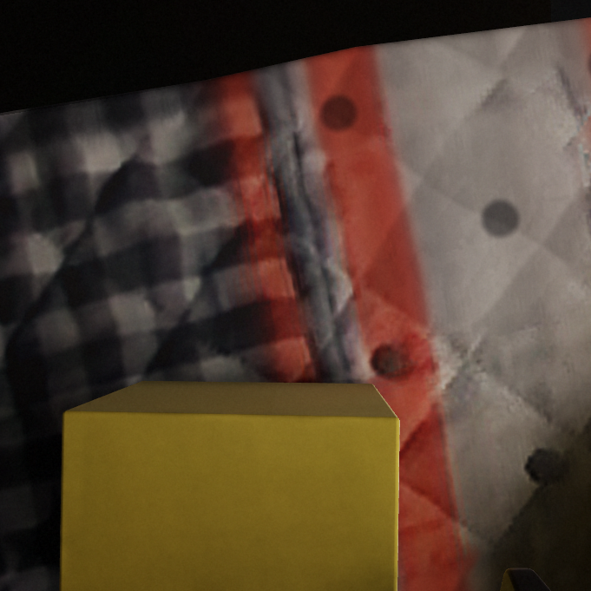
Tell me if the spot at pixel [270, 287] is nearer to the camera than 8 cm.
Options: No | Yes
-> No
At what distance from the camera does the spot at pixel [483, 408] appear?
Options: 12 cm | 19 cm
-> 19 cm
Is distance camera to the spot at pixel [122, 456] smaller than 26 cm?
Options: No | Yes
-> Yes
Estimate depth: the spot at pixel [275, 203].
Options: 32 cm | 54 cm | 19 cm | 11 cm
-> 19 cm
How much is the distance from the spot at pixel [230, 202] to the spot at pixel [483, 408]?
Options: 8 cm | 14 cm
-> 8 cm
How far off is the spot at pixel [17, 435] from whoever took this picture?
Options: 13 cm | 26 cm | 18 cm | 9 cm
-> 18 cm
